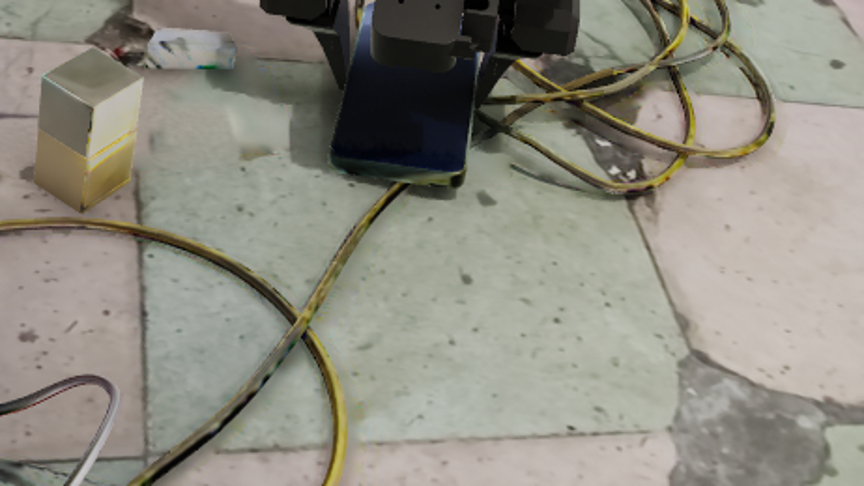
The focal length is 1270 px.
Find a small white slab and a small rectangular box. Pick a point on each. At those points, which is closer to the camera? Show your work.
Small white slab: pixel (186, 43), depth ≈ 78.0 cm
Small rectangular box: pixel (94, 156), depth ≈ 65.5 cm
Comparison: 65.5 < 78.0
Closer: small rectangular box
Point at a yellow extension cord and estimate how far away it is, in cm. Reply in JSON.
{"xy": [711, 154], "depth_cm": 88.1}
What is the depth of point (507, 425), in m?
0.66
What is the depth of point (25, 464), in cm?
55.7
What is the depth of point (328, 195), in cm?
74.5
